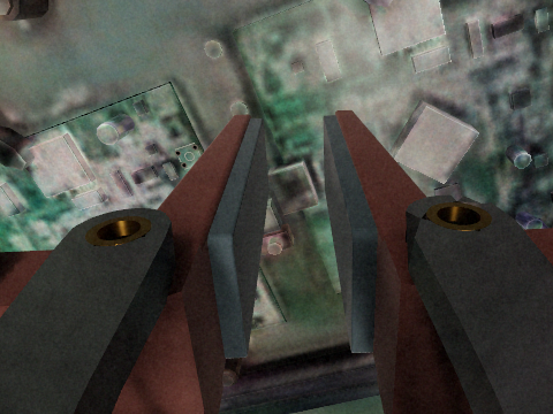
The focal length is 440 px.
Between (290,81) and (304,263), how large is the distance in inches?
2.62

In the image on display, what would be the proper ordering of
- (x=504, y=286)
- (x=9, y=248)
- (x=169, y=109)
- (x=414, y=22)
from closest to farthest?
(x=504, y=286), (x=414, y=22), (x=169, y=109), (x=9, y=248)

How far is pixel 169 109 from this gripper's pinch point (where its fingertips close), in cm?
5.3

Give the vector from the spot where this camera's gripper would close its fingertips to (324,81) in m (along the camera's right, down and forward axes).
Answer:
(0.010, -0.026, 0.023)

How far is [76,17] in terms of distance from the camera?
0.429 feet

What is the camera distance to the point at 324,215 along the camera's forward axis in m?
0.152

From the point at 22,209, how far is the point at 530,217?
173 millimetres

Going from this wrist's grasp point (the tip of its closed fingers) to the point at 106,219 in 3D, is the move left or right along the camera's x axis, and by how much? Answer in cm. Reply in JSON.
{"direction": "left", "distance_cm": 2.2}

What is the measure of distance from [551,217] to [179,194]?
13.5cm

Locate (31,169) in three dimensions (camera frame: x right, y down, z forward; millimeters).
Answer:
(-80, -12, 151)

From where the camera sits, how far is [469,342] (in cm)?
2.6

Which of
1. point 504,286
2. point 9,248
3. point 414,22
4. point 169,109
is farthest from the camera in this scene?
point 9,248

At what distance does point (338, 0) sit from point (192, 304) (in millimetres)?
104

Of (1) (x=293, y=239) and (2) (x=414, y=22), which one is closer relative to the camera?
(2) (x=414, y=22)

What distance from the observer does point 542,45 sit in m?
0.121

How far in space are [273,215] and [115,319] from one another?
4.65 inches

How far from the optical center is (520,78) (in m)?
0.125

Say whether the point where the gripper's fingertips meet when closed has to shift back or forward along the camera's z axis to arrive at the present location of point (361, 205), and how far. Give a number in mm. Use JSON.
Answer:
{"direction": "back", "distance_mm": 50}

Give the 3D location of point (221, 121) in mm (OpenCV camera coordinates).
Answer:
(-17, -27, 141)

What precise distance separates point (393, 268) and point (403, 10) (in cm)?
9.8

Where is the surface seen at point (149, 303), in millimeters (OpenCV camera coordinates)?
(-10, 8, 36)

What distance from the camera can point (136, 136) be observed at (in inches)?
5.72

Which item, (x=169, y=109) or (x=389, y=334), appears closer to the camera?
(x=389, y=334)

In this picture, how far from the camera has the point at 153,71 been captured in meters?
0.136

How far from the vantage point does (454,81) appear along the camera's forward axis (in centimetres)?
12.7

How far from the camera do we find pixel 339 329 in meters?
0.176

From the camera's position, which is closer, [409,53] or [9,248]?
[409,53]
